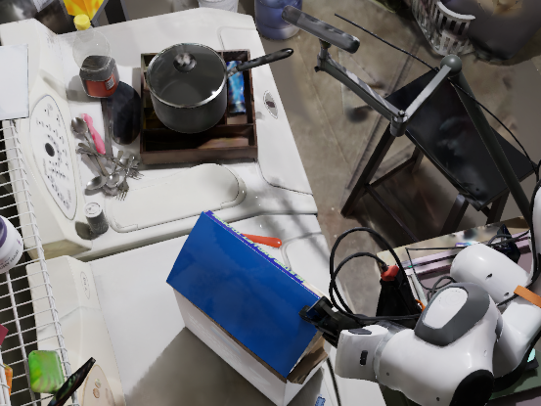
If you measured from the camera, would the spot at (473, 0) or the large box at (268, 346) be closer?
large box at (268, 346)

What's the camera's distance to the spot at (479, 3) (m)? Digits only.
2.67

Which is closer: the spot at (237, 106), the spot at (218, 384)?
spot at (218, 384)

Distance of the spot at (260, 60) from the lens (m)? Digits only.
1.59

Please report the distance between the lens and the spot at (523, 375). In m, please. Digits only.
1.53

Estimate the camera's range to the spot at (5, 82). In m, please. Digits only.
1.40

Determine the distance from the spot at (473, 0) to the large box at (268, 346). In m, please. Digits only.
2.02

